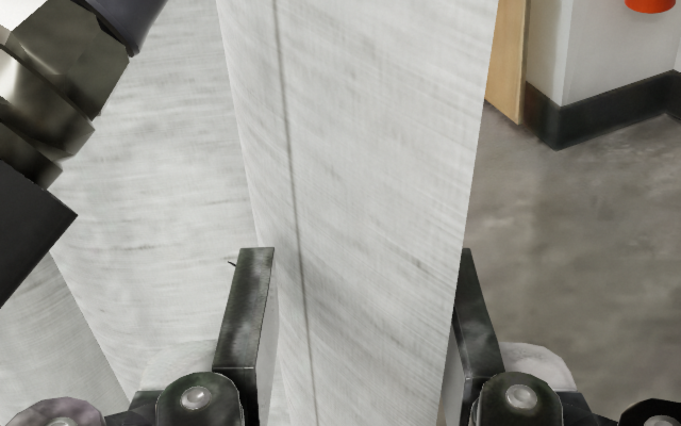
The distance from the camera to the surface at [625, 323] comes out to 1644 millimetres.
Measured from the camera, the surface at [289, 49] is 105 millimetres away.
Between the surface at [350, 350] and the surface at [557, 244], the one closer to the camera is the surface at [350, 350].
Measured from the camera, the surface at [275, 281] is 143 millimetres away.
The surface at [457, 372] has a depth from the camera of 119 millimetres.
